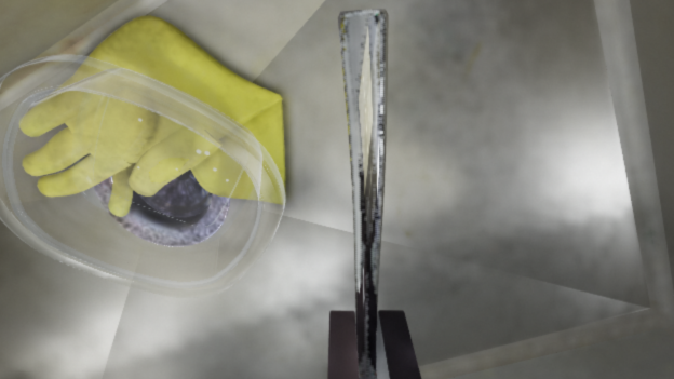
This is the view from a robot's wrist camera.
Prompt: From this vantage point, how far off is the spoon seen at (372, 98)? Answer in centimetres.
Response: 6.3 cm

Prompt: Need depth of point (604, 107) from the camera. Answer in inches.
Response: 8.5 in

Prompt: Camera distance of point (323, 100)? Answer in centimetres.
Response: 23.7 cm

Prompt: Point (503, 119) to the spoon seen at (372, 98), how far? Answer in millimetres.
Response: 200 mm

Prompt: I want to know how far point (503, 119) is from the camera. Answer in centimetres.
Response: 22.7 cm

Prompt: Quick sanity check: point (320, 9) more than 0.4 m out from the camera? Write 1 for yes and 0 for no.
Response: 0

